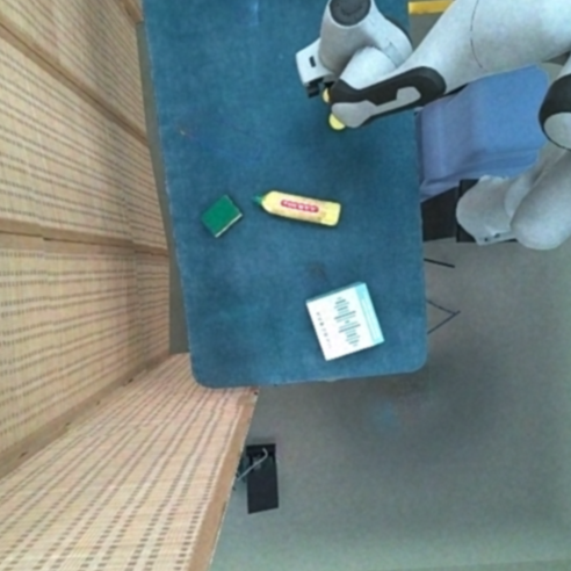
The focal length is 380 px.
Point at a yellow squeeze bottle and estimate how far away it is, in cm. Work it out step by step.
Location: (286, 208)
Endpoints: (262, 200), (338, 215)
Size in the image = sqrt((338 - 262)^2 + (215 - 200)^2) = 77 px
Real size ≈ 21.1 cm
Distance from the camera = focal length * real size / size in the image = 380 * 21.1 / 77 = 104.1 cm
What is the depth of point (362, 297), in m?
1.01
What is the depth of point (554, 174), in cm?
64.5
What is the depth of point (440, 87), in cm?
55.5
